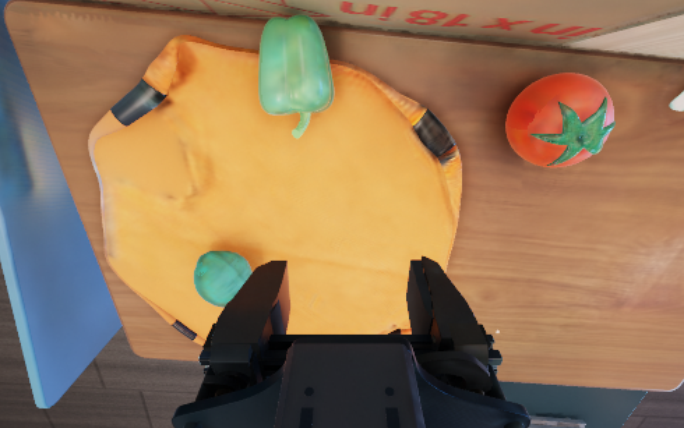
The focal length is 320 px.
[INFO] farther one between the spot at pixel <162, 181> and the red tomato at <554, 110>: the spot at pixel <162, 181>
[INFO] depth at the green bell pepper at <295, 70>: 19.1 cm
[INFO] the spot at pixel <277, 64> z-depth: 19.1 cm
[INFO] lens-to-spot at pixel <383, 31> distance: 22.3 cm
[INFO] the red tomato at <554, 110> to the spot at pixel <507, 352> straight line: 26.7 cm
[INFO] the spot at pixel <289, 186> z-depth: 26.4 cm
